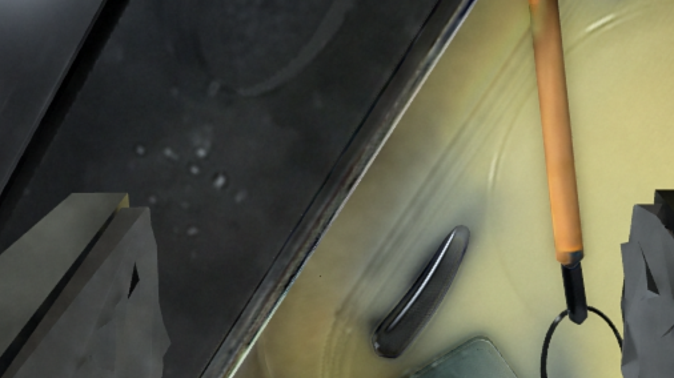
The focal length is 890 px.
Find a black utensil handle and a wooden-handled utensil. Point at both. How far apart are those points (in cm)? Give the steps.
Black utensil handle: at (429, 300), depth ~ 49.1 cm
Wooden-handled utensil: at (557, 176), depth ~ 47.0 cm
Gap in the image plane ~ 9.5 cm
Depth gap = 49.1 - 47.0 = 2.1 cm
Distance = sqrt(gap in the image plane**2 + depth gap**2) = sqrt(9.5**2 + 2.1**2) = 9.7 cm
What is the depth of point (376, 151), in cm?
33.2
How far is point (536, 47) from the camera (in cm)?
45.4
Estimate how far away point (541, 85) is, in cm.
45.9
